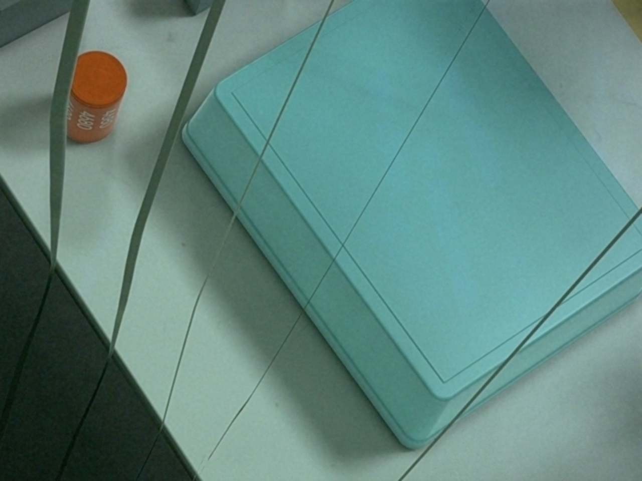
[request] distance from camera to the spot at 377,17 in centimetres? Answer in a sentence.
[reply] The spot at 377,17 appears at a camera distance of 202cm.
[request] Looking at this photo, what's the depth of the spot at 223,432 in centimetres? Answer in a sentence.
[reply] The estimated depth of the spot at 223,432 from the camera is 200cm.
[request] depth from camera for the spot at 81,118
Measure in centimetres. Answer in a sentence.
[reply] The photo places the spot at 81,118 at a depth of 201cm.
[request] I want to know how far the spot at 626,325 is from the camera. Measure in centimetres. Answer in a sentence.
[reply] The estimated depth of the spot at 626,325 from the camera is 209cm.
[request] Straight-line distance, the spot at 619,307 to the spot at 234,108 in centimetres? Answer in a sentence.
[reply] The real-world distance between the spot at 619,307 and the spot at 234,108 is approximately 35cm.
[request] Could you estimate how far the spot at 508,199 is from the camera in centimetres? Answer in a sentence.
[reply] In camera coordinates, the spot at 508,199 has a depth of 199cm.
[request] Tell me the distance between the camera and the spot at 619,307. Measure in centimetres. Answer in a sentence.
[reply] Judging by eye, the spot at 619,307 is 207cm from the camera.
